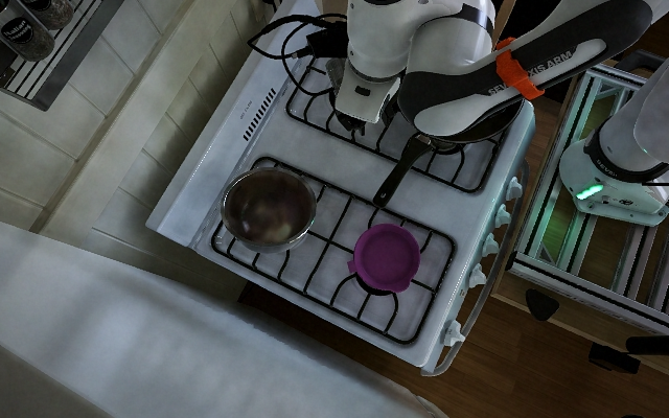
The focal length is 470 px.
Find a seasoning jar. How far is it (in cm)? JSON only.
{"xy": [18, 33], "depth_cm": 49.4}
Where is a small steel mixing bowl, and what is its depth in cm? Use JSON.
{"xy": [274, 210], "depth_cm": 95.5}
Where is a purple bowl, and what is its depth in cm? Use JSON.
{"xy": [391, 265], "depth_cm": 89.8}
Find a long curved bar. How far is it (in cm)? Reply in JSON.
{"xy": [506, 242], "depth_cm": 107.8}
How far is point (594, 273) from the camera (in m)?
0.944
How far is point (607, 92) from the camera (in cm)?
102.1
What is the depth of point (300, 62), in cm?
106.5
